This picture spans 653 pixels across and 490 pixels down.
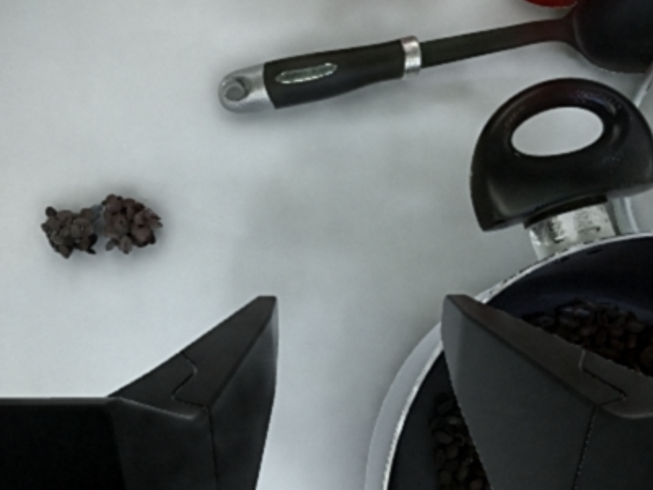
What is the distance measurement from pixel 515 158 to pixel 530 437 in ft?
0.541

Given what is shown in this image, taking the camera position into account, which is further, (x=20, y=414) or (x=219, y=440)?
(x=219, y=440)

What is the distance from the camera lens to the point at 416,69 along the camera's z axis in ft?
1.062

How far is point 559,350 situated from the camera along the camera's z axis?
0.255 ft

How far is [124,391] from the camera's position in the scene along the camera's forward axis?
6.3 centimetres

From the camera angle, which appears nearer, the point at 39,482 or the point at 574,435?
the point at 39,482

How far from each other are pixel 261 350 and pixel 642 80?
0.342 m

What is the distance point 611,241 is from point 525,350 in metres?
0.163

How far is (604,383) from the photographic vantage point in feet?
0.221

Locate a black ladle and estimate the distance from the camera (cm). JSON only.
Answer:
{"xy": [639, 5], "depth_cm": 35.5}

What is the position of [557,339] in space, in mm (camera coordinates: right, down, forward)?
(37, 15, 83)

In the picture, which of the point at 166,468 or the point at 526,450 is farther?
the point at 526,450

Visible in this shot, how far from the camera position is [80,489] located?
0.127 feet

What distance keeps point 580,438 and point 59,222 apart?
0.308 meters

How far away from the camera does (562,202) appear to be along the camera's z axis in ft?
0.726

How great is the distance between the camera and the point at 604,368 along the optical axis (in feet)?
0.235

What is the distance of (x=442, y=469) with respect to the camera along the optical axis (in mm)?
283

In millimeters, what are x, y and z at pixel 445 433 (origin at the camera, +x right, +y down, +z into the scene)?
(66, 106, 283)
